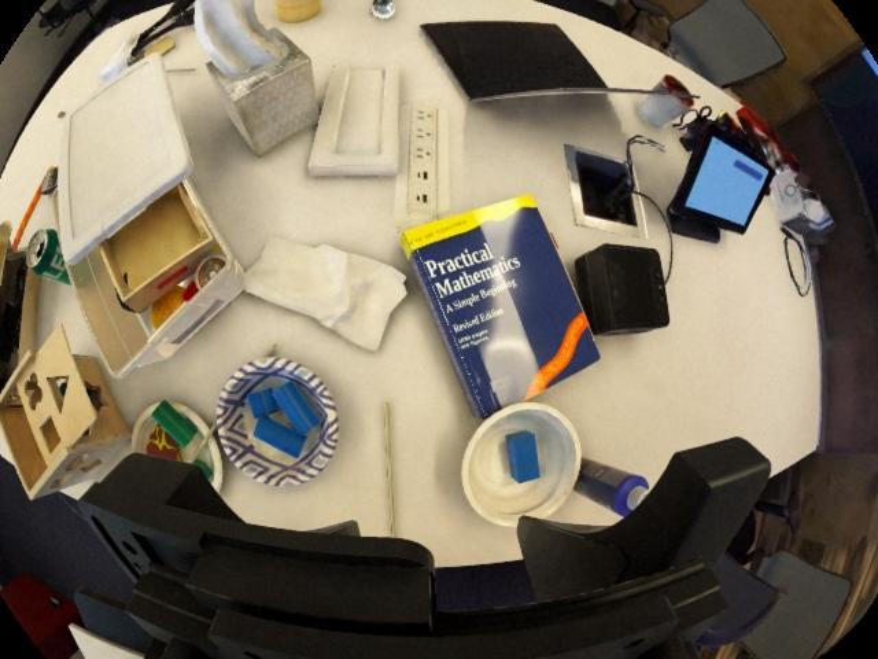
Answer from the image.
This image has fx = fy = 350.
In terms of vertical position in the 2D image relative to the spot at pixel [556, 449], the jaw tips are further down.
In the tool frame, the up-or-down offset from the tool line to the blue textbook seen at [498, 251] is 88mm up.
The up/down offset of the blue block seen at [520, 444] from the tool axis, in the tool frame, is 132mm down.
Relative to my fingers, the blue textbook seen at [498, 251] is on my right.
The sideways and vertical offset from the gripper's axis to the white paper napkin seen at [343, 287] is 104mm to the left and 50mm up.
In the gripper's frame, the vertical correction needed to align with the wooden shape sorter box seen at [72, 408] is 23mm down.
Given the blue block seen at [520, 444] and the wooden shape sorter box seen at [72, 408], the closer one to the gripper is the blue block.
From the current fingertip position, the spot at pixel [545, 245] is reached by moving 147mm to the right, 97mm up and 339mm forward.
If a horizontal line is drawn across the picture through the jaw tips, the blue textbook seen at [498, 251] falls above it.
